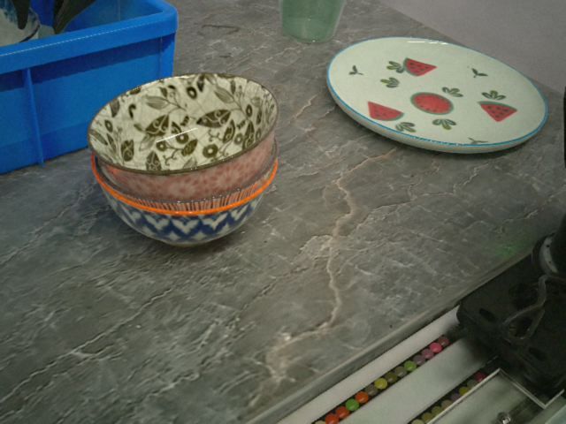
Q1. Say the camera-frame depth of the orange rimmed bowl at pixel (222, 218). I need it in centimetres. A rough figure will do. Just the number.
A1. 38

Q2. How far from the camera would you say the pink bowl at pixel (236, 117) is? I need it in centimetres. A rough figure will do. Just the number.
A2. 43

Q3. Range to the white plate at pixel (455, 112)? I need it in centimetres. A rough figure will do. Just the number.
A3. 59

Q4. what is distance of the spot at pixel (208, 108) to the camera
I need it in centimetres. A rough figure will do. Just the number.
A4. 44

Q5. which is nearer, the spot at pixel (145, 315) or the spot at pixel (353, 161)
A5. spot at pixel (145, 315)

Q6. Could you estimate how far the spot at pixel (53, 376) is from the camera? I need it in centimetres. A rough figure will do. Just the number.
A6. 34

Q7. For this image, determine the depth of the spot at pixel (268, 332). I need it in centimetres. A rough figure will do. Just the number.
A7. 38

